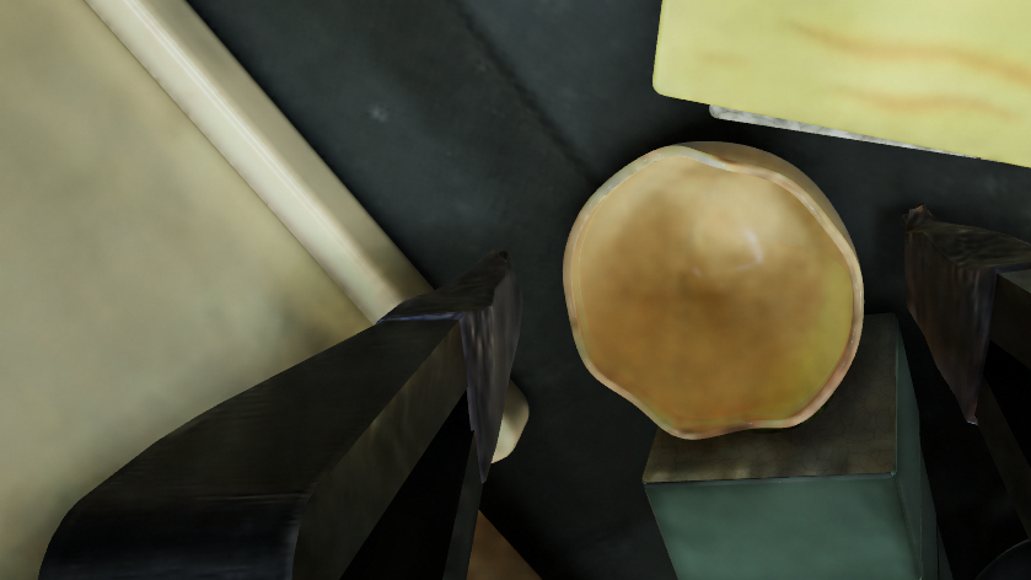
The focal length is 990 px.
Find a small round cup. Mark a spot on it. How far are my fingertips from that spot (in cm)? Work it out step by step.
Where the fingertips would meet: pixel (703, 244), depth ≈ 15.3 cm
Small round cup: pixel (667, 323), depth ≈ 16.1 cm
Ahead = object depth - fingertip depth = 16.1 - 15.3 = 0.8 cm
Right of the fingertips ≈ -0.5 cm
Down from the fingertips ≈ 1.4 cm
Straight-line distance = √(ahead² + right² + down²) = √(0.8² + (-0.5)² + 1.4²) = 1.7 cm
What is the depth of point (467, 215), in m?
0.18
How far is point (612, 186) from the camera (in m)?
0.14
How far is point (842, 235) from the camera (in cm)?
13.2
